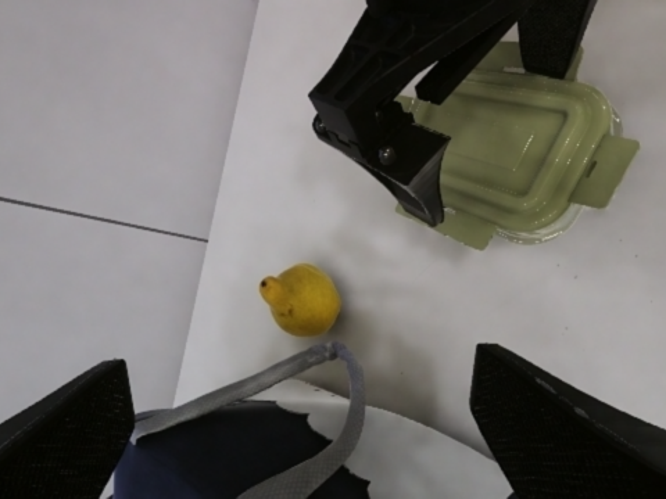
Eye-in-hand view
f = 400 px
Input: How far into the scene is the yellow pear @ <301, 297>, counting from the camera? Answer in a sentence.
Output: It's roughly 36.8 centimeters from the lens.
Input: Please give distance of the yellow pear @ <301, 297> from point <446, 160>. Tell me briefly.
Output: Somewhere around 17.4 centimeters.
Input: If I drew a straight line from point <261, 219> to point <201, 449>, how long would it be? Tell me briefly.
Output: About 34.2 centimeters.
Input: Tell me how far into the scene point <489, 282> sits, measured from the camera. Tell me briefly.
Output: 31.5 centimeters.
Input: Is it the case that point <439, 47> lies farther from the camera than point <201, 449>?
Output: no
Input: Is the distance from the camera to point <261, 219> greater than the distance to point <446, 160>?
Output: yes
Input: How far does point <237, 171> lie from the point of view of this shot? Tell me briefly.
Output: Maybe 58.7 centimeters.
